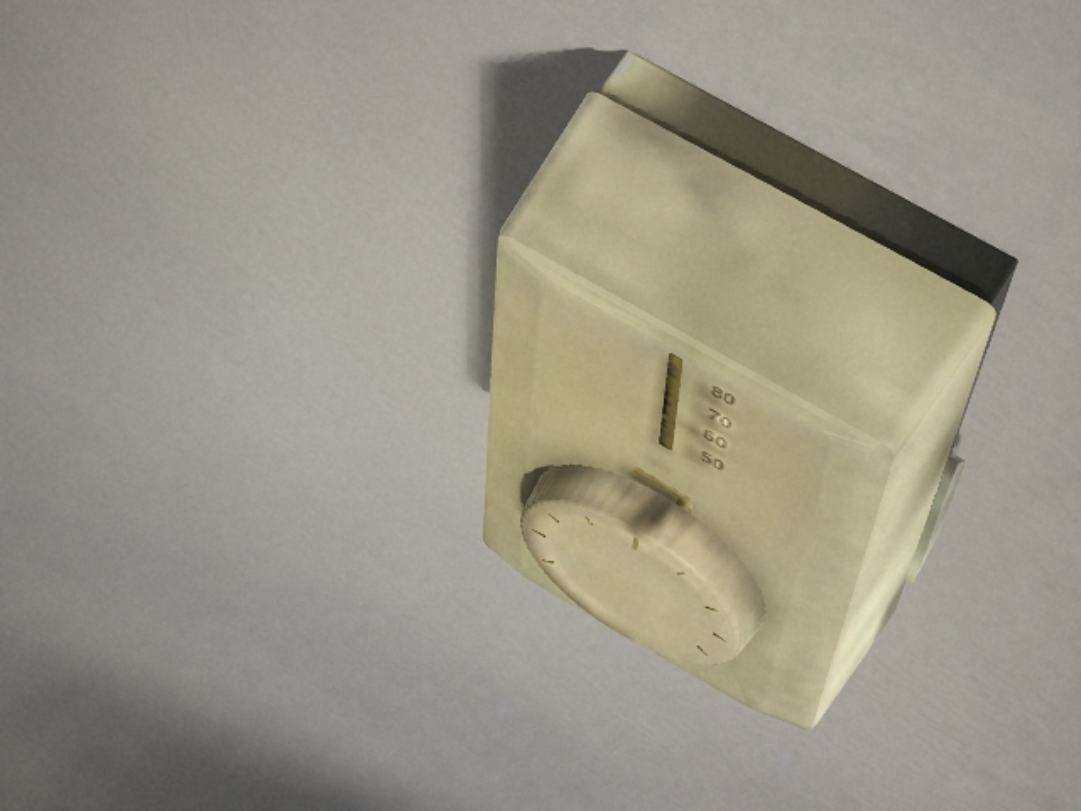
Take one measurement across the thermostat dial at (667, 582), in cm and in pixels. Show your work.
Actual size ≈ 4.4 cm
Edge pixels: (532, 492), (751, 638)
Size in the image = √((751 − 532)² + (638 − 492)²) = 263 px
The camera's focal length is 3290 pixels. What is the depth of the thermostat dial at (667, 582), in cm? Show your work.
Distance from the camera = focal length × actual size ÷ size in the image = 3290 × 4.4 ÷ 263 = 55.0 cm
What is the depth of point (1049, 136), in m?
0.468
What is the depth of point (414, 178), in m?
0.586
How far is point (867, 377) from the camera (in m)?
0.486
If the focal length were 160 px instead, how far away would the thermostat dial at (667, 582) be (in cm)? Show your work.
Distance from the camera = focal length × actual size ÷ size in the image = 160 × 4.4 ÷ 263 = 2.7 cm
